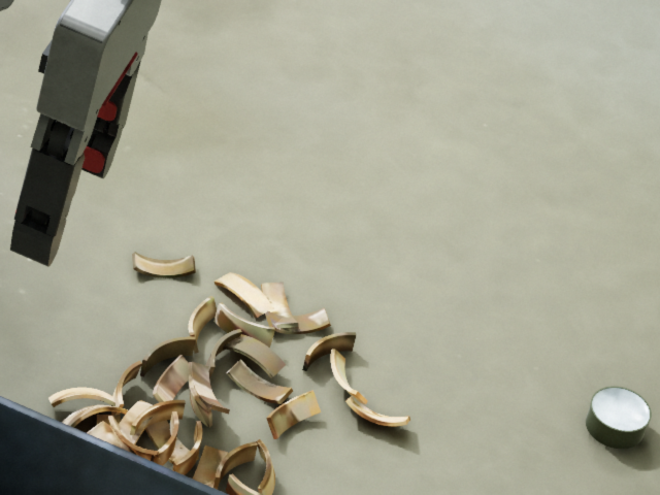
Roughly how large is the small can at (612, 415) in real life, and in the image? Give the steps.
Actual size ≈ 5.8 cm
Edge pixels: (589, 408), (646, 427)
Size in pixels = √((646 − 589)² + (427 − 408)²) = 60 px
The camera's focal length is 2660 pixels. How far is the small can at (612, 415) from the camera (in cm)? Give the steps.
Depth = focal length × actual size ÷ size in pixels = 2660 × 5.8 ÷ 60 = 257.1 cm
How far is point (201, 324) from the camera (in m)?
2.644
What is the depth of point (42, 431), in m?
2.381
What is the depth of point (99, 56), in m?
2.215
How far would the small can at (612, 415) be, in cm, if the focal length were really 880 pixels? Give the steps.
Depth = focal length × actual size ÷ size in pixels = 880 × 5.8 ÷ 60 = 85.1 cm
